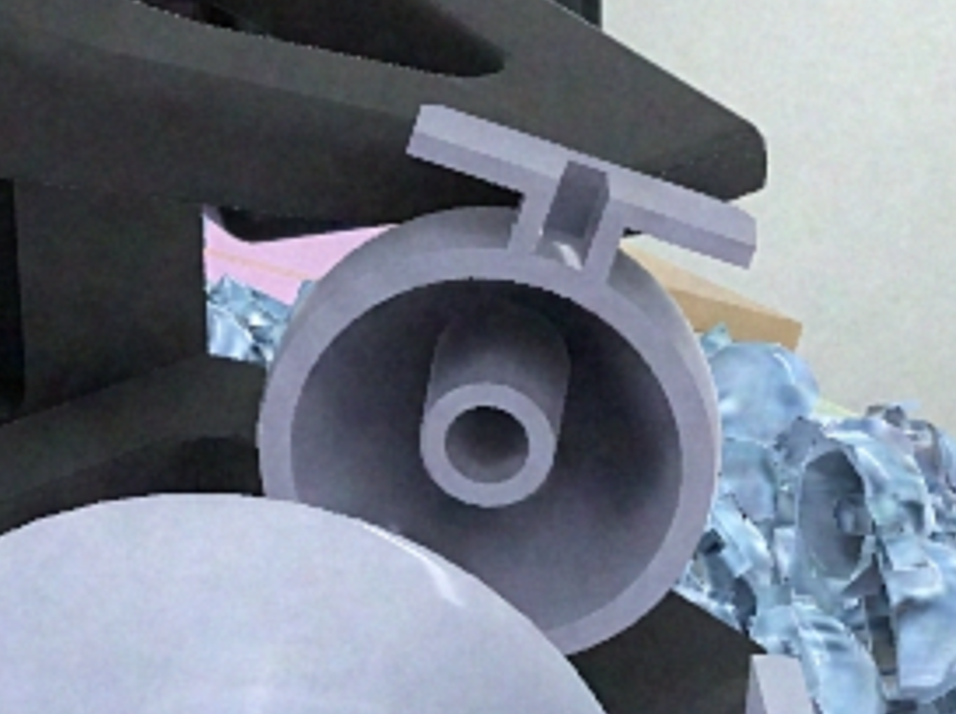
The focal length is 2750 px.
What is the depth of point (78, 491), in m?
0.199
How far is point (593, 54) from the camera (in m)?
0.161
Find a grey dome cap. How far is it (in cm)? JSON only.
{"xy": [407, 404], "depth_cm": 15.5}
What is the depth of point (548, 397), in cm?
14.6
